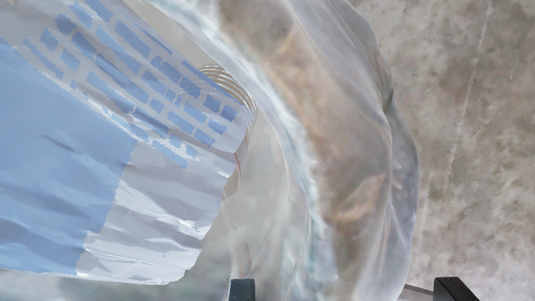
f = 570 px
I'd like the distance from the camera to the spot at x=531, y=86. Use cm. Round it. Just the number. 41
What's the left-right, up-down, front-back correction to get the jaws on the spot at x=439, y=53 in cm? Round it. 11 to the right, then 7 up, then 25 forward
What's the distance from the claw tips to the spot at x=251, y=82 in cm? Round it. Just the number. 7
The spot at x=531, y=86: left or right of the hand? right
